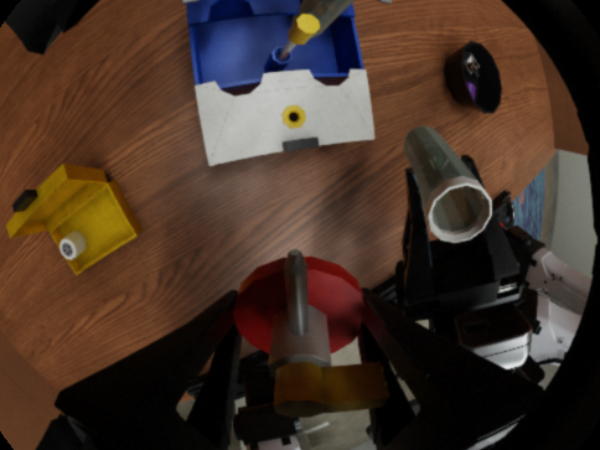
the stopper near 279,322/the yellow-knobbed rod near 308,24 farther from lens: yellow-knobbed rod
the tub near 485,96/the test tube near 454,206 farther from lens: tub
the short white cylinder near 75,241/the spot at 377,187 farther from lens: spot at 377,187
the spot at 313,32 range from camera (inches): 5.4
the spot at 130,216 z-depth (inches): 9.7
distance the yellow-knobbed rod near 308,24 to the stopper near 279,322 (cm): 18.4
